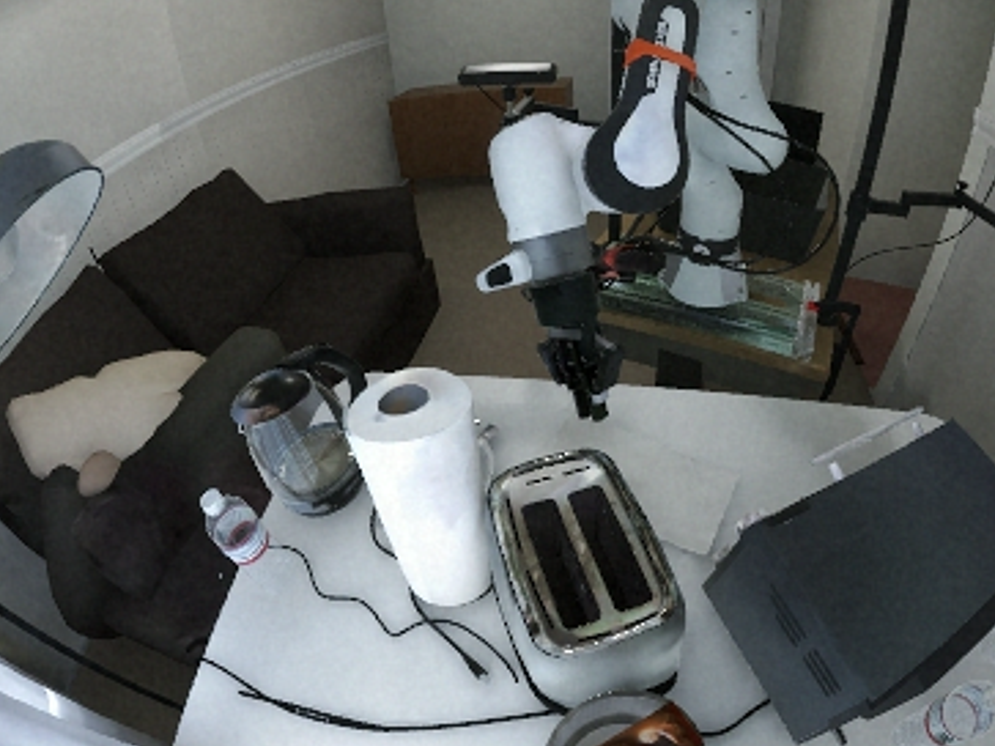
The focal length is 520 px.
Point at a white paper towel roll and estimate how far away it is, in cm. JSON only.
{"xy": [409, 470], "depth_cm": 43.4}
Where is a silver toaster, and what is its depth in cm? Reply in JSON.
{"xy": [593, 569], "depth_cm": 46.0}
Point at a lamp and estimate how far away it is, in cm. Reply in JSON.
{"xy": [42, 207], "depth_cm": 24.9}
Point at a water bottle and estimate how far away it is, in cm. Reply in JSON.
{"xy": [960, 711], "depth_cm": 35.2}
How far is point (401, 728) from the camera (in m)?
0.51
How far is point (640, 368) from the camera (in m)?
2.03
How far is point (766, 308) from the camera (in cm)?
97.6
